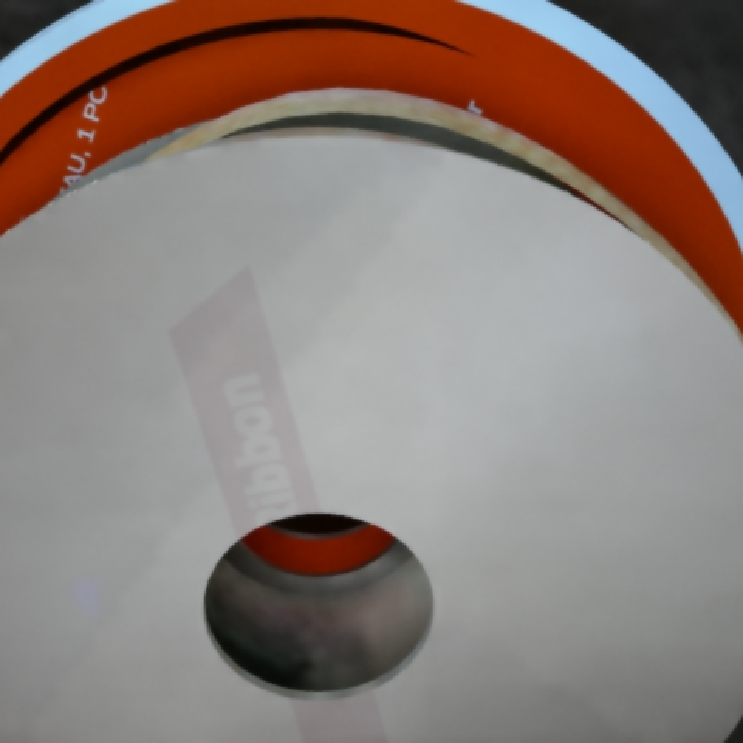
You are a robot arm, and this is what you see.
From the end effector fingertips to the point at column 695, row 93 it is 8.9 cm.
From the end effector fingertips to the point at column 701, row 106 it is 8.9 cm.
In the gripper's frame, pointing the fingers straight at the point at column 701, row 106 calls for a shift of 5.2 cm to the right and 5.9 cm up.
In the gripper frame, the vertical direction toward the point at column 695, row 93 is up.
